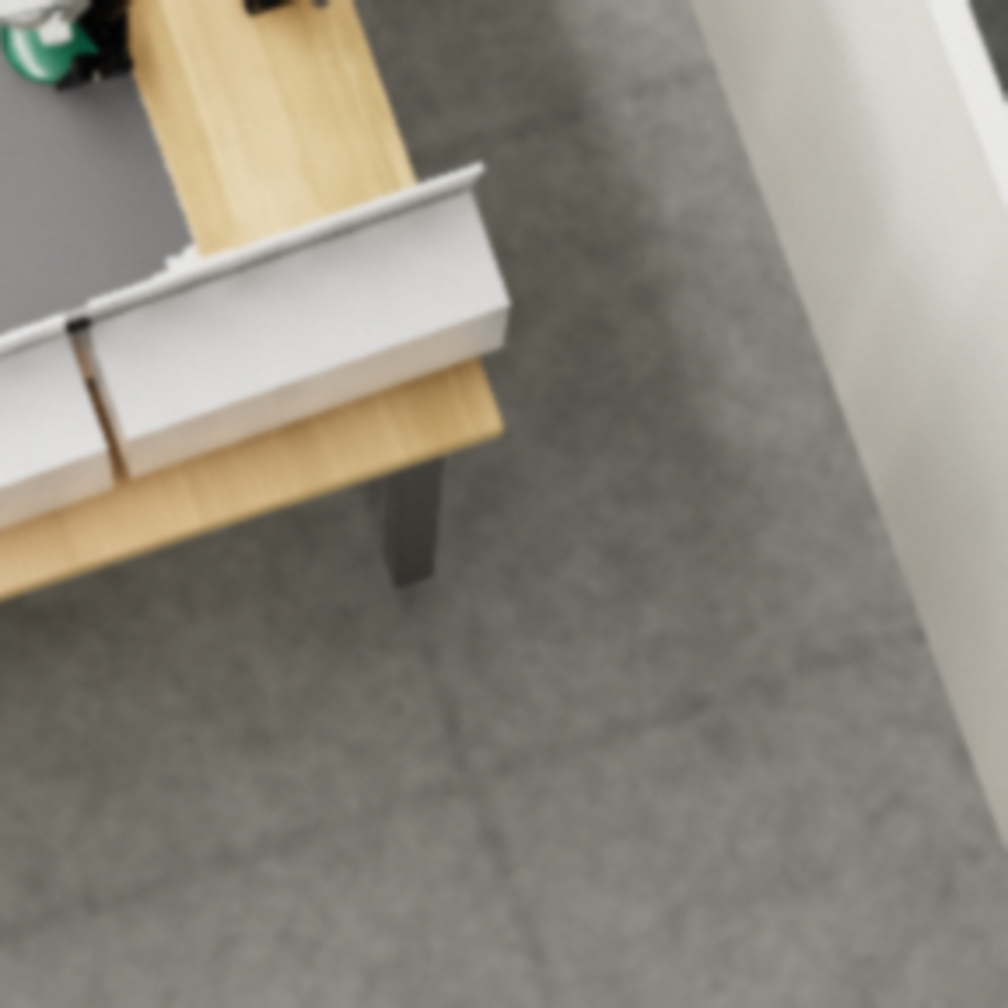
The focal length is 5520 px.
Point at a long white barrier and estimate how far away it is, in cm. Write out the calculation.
Location: (341, 330)
Opposite edges: (98, 394), (493, 254)
Size in pixels = sqrt((493 - 98)^2 + (394 - 254)^2) = 419 px
Real size ≈ 34.2 cm
Depth = focal length * real size / size in pixels = 5520 * 34.2 / 419 = 450.6 cm
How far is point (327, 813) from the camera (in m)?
5.312
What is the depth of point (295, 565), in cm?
536.7
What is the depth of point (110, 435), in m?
4.644
